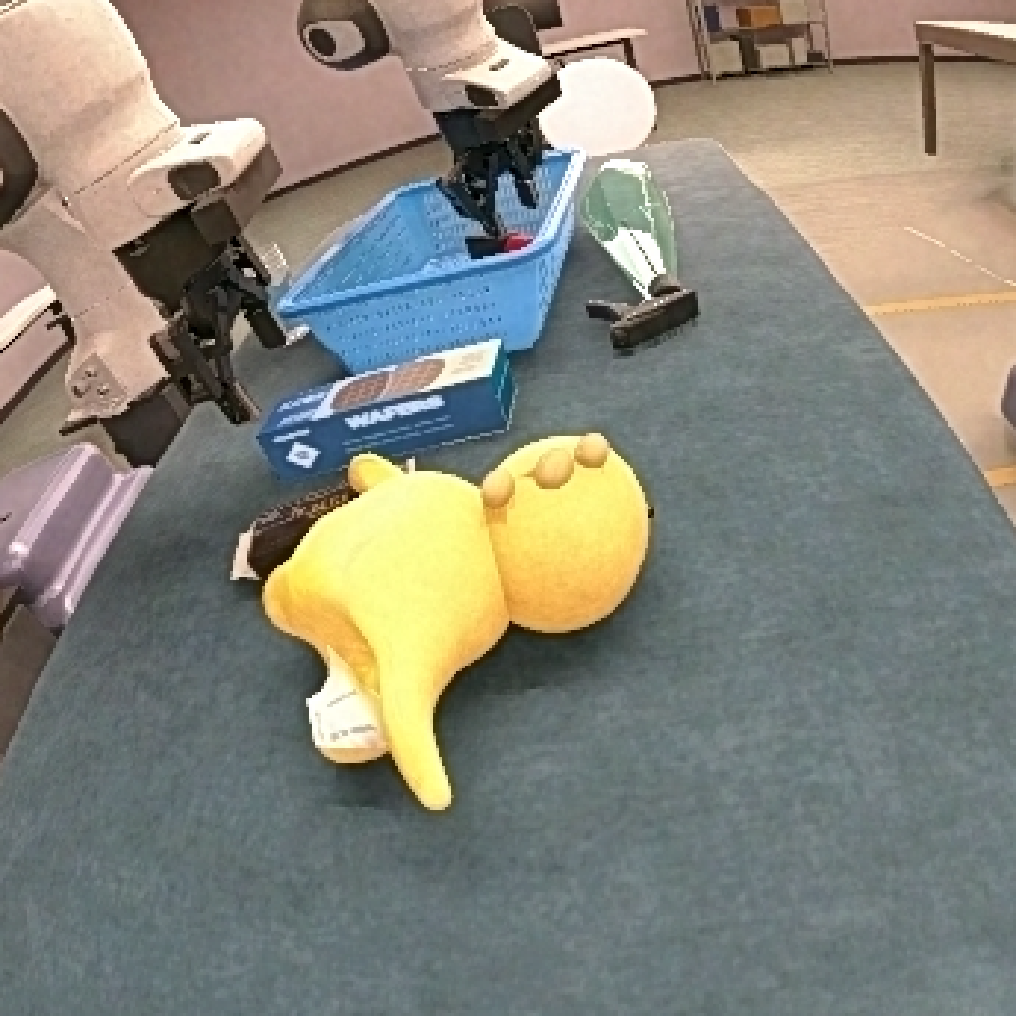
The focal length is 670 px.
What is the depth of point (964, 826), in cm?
21.8
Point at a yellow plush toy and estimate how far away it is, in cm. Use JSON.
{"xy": [390, 555], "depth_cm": 28.2}
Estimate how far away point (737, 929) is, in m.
0.220
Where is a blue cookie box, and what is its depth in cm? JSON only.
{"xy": [481, 399], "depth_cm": 47.8}
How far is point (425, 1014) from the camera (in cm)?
22.1
